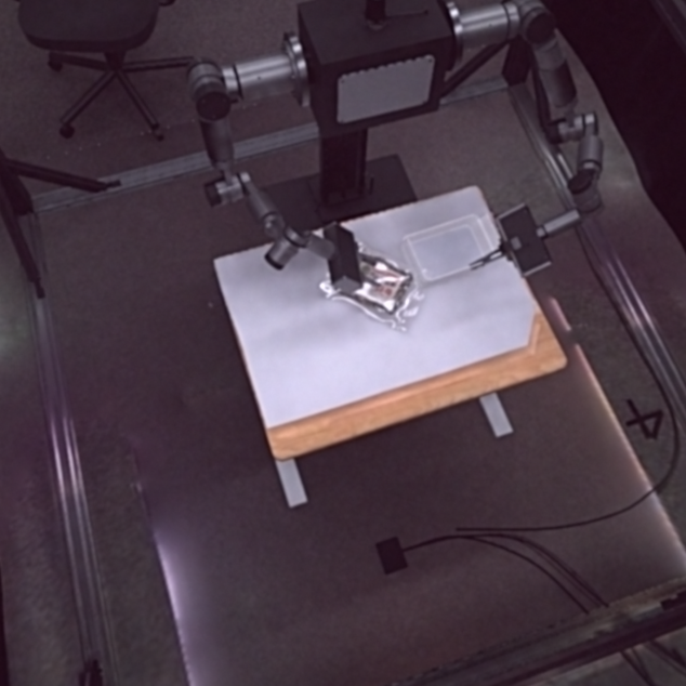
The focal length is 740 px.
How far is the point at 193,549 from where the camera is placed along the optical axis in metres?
2.321

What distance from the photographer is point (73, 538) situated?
2.310m

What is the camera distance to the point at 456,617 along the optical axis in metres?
2.250

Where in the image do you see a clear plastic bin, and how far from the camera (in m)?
[431,248], 1.924 m

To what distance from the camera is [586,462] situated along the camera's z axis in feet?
8.051

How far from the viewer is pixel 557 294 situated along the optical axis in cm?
271.0

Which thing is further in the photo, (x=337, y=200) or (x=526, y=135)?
(x=526, y=135)

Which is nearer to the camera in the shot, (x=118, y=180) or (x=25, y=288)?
(x=25, y=288)

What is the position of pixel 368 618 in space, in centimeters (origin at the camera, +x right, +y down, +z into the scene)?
(7.8, 84.0, 224.5)

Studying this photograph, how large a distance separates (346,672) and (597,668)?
0.750 meters

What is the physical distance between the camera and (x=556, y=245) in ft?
9.176

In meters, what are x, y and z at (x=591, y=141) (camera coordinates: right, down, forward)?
(0.594, -0.483, 1.765)

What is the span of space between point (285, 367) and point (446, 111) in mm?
1658

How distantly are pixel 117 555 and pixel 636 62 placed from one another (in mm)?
2607

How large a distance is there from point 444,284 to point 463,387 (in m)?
0.293

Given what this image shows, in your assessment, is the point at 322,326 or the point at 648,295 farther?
the point at 648,295

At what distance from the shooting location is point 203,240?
2.782 meters

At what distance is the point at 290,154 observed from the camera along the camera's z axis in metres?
2.952
